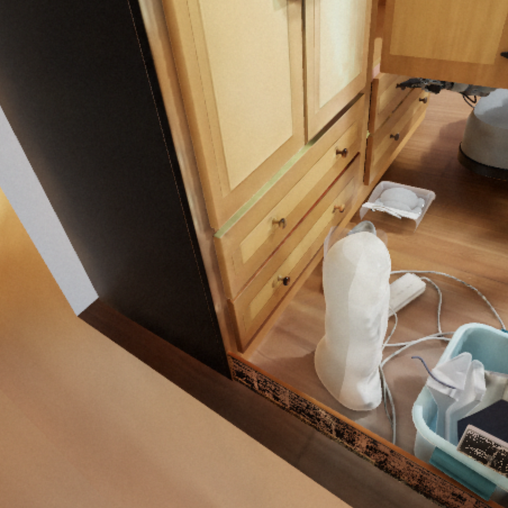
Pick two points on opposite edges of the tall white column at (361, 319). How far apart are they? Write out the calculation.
Actual span ≈ 13.3 cm
Edges: (324, 316), (387, 321)
Span in pixels = √((387 − 324)² + (321 − 316)²) = 63 px
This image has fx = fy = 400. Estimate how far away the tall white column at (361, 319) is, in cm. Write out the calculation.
Distance from the camera = focal length × actual span ÷ span in pixels = 400 × 13.3 ÷ 63 = 84.4 cm
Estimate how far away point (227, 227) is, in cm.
83.8
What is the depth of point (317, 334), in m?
1.19
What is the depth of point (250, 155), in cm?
81.2
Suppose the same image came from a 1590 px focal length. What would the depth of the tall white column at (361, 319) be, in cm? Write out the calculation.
Distance from the camera = focal length × actual span ÷ span in pixels = 1590 × 13.3 ÷ 63 = 335.7 cm
